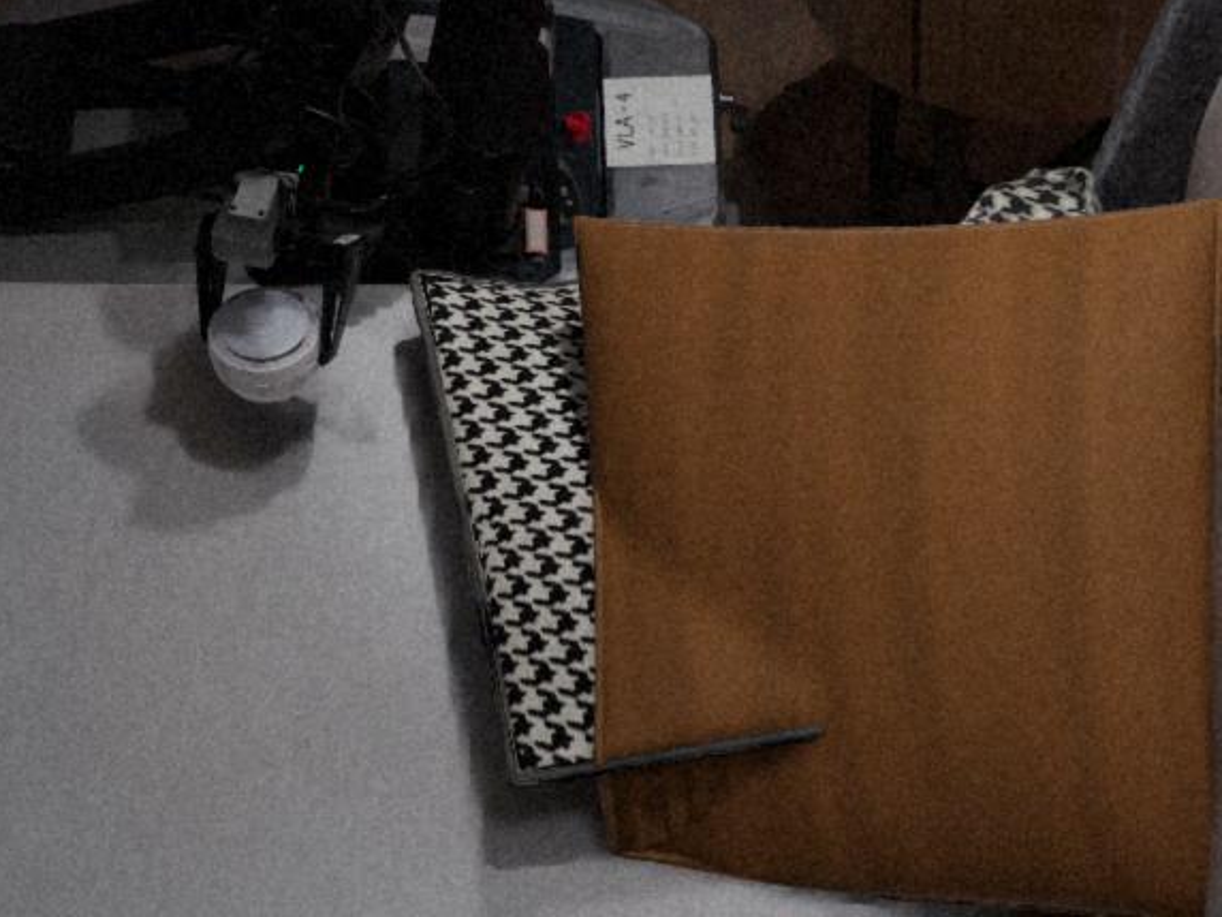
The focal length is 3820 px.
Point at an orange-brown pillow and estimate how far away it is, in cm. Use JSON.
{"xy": [778, 550], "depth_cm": 241.5}
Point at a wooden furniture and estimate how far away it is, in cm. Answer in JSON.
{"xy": [876, 11], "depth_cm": 303.7}
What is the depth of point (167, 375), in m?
2.766
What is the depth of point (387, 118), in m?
2.966
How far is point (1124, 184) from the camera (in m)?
2.674
